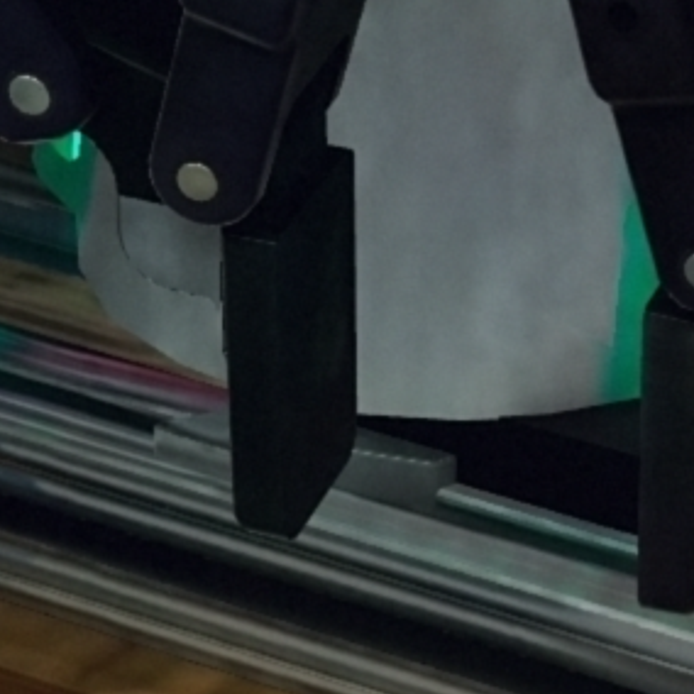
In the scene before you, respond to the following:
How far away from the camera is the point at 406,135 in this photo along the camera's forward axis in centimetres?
95.4

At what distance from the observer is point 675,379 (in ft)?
1.663

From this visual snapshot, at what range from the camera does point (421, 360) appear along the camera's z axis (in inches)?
38.02

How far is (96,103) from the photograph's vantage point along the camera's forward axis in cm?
51.7

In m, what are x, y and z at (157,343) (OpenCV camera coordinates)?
(-0.037, -0.001, 0.990)

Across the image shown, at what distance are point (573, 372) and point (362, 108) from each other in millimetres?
66

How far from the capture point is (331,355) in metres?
0.539

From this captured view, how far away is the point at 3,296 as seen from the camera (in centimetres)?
114.1

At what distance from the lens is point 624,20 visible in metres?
0.480

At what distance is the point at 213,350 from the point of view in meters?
0.980

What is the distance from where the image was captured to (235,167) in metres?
0.510

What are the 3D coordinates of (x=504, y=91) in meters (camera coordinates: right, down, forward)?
(0.029, -0.048, 0.951)

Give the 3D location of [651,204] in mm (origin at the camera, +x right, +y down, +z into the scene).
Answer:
(30, -14, 494)

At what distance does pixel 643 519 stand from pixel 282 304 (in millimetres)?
43
